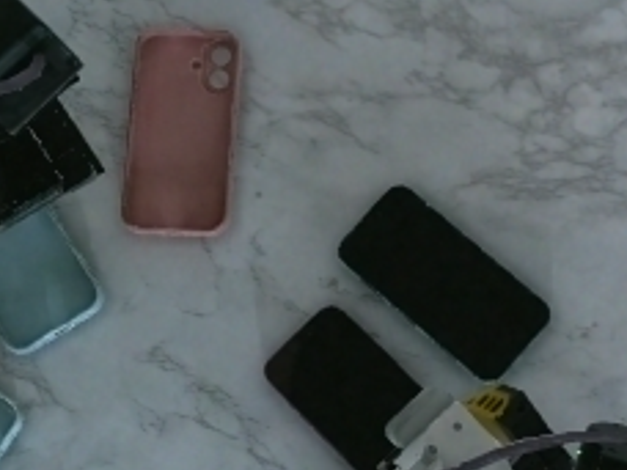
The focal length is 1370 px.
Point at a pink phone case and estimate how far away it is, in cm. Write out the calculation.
Position in the image: (166, 83)
Opposite edges: (129, 128), (236, 136)
Size in pixels = √((236 - 129)² + (136 - 128)²) = 107 px
Actual size ≈ 7.6 cm
Depth = focal length × actual size / size in pixels = 1370 × 7.6 / 107 = 97.3 cm
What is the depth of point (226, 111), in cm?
97.3
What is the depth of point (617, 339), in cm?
94.8
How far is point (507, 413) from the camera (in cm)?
85.0
